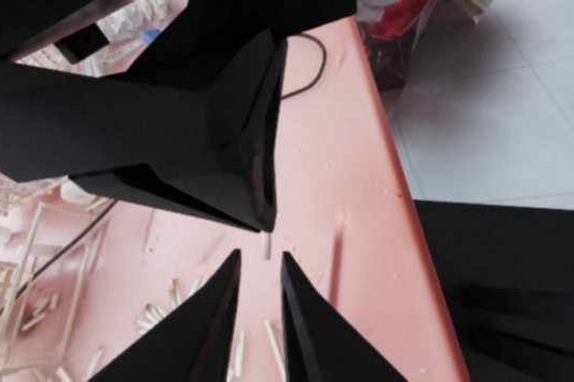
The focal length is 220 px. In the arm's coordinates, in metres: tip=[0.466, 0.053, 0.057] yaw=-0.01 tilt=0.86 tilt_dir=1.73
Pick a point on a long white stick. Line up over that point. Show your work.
Long white stick: pixel (277, 347)
Spot straight below the gripper: (282, 267)
Offset right in the picture ≈ -0.002 m
Offset up in the picture ≈ -0.058 m
Picture right, in the arm's axes = (cos(yaw), sin(yaw)) = (cos(-0.01), sin(-0.01)) = (1.000, -0.010)
Picture up, in the arm's axes = (-sin(yaw), cos(yaw)) = (0.010, 1.000)
Move = offset right × picture right + offset up × picture up = -0.002 × (1.000, -0.010) + (-0.058) × (0.010, 1.000) = (-0.003, -0.058) m
Goal = tip + move = (0.466, 0.053) + (-0.003, -0.058) = (0.463, -0.005) m
Distance to move = √((-0.003)² + (-0.058)²) = 0.058 m
Lined up before moving (within 0.02 m)? 0.058 ≥ 0.02, so no
